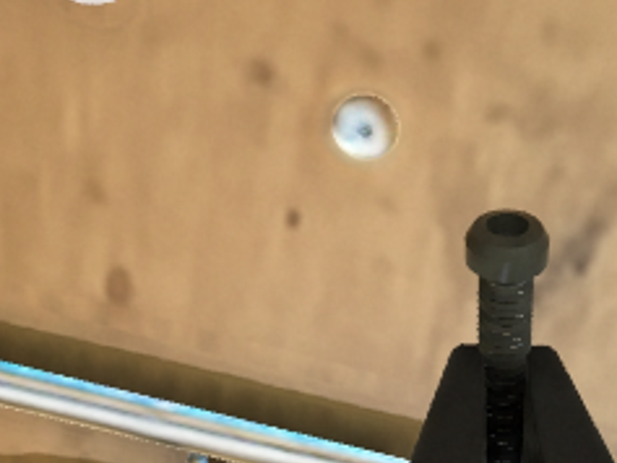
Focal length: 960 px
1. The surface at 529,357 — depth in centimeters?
10.0 cm
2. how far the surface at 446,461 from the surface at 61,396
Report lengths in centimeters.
16.3 cm
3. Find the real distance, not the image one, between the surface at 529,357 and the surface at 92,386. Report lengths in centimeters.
15.4 cm
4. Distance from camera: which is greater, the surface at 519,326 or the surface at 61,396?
the surface at 61,396
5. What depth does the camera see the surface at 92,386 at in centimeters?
23.4 cm
